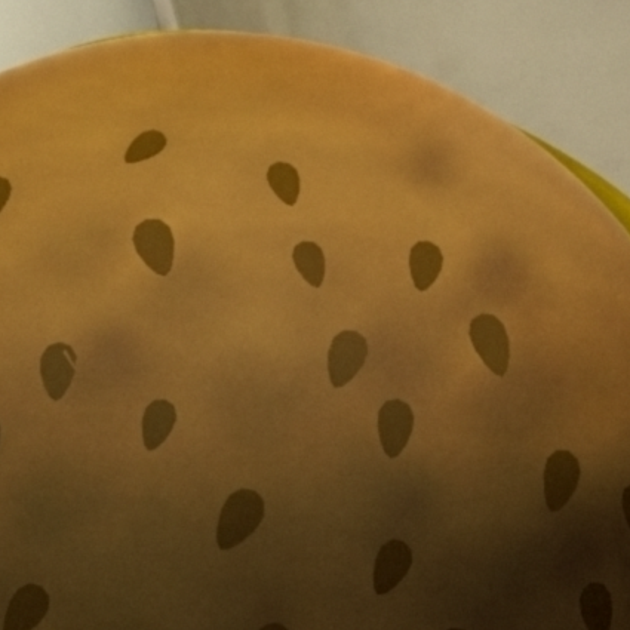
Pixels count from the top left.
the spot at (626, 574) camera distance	85 mm
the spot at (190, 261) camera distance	83 mm
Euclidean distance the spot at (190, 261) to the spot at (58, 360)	9 mm
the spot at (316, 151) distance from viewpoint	87 mm
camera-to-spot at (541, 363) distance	85 mm
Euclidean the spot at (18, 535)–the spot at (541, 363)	29 mm
